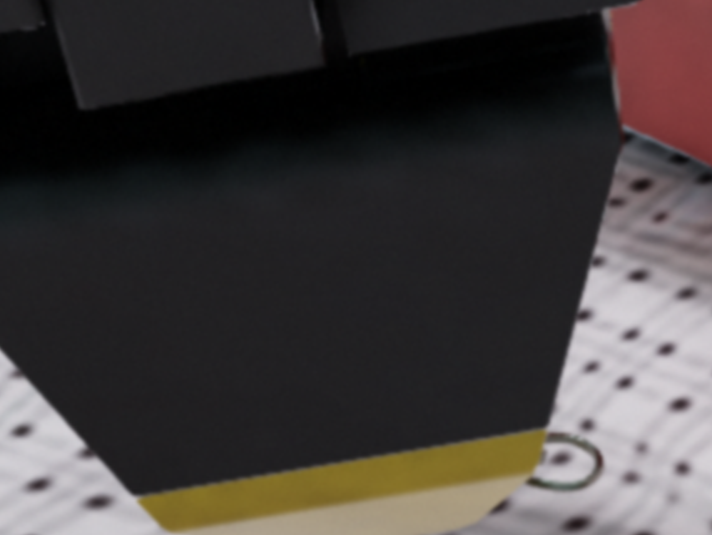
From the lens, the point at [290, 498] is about 39.5 cm away.
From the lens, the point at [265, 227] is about 37.6 cm away.
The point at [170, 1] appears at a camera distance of 34.1 cm.
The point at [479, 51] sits 37.5 cm from the camera.
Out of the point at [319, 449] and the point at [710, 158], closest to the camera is the point at [319, 449].
